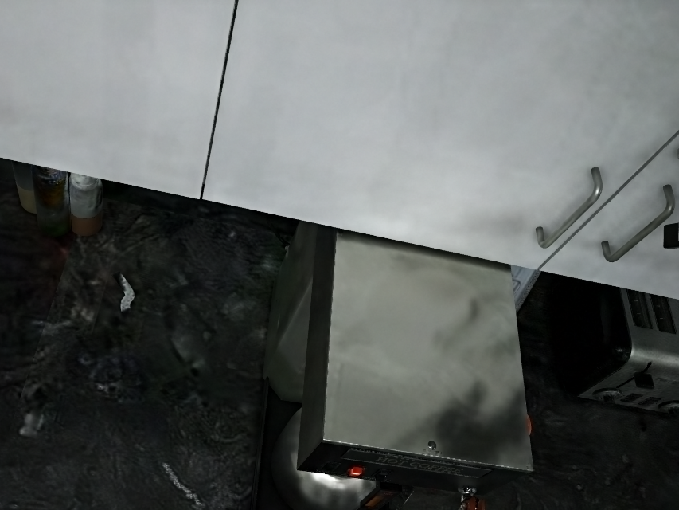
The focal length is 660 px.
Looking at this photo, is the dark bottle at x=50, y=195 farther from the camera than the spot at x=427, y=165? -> Yep
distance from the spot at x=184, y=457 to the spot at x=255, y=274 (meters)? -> Roughly 0.352 m
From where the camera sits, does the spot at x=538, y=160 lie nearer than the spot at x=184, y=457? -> Yep
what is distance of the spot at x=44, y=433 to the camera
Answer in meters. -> Roughly 0.964 m
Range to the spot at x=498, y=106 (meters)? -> Roughly 0.575 m
